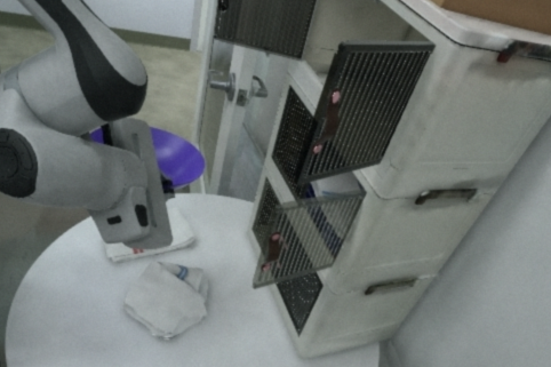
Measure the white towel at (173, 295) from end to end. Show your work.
Physical span ≈ 19.4 cm
Edge pixels: (146, 326), (198, 267)
Span in the image = sqrt((198 - 146)^2 + (326 - 267)^2) = 79 px
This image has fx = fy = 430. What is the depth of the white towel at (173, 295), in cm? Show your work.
Depth = focal length * physical span / span in the image = 430 * 19.4 / 79 = 105.6 cm
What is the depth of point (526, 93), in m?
0.689
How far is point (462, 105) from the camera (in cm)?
65.1
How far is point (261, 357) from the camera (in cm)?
105.6
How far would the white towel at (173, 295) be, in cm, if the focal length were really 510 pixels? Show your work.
Depth = focal length * physical span / span in the image = 510 * 19.4 / 79 = 125.2 cm
